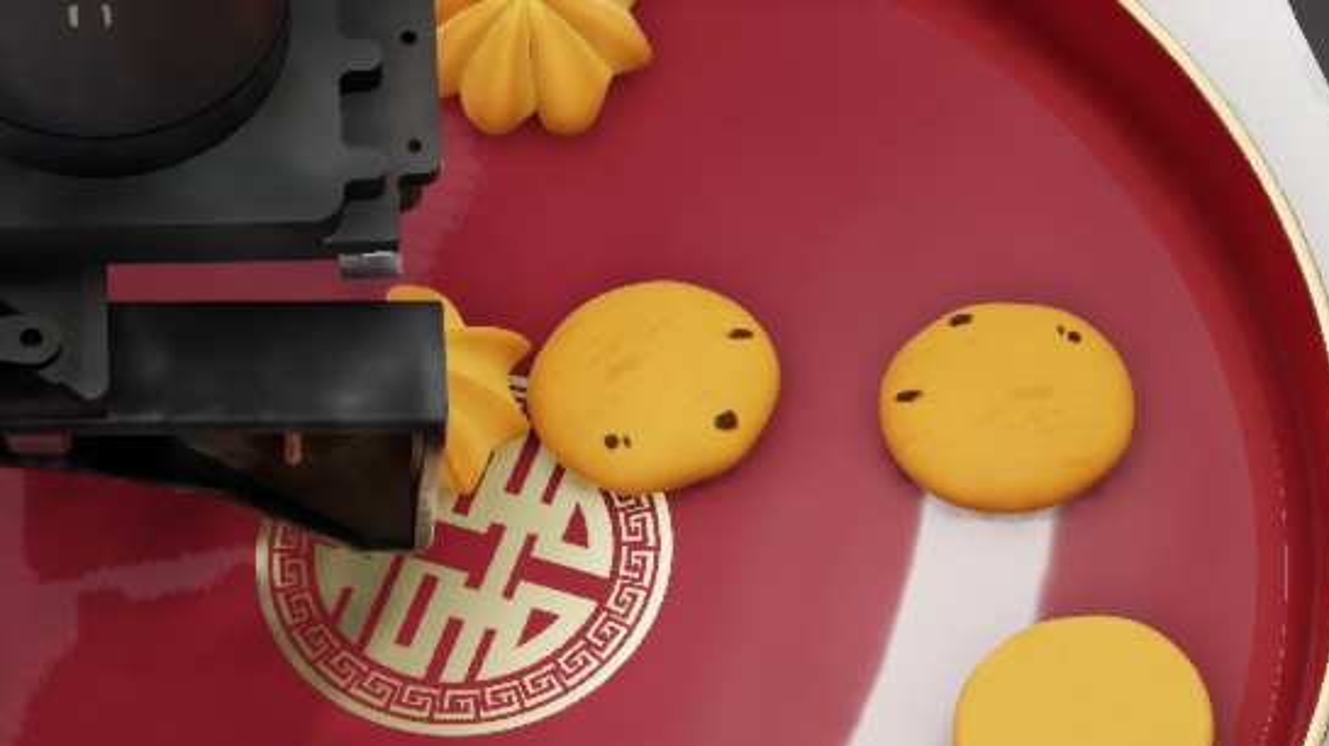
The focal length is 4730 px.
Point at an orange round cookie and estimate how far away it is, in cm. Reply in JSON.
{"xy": [1013, 391], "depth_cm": 80.7}
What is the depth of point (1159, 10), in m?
0.863
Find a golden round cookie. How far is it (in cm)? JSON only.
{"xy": [1054, 717], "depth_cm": 77.6}
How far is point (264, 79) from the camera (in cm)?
70.2
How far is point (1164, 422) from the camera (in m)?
0.814
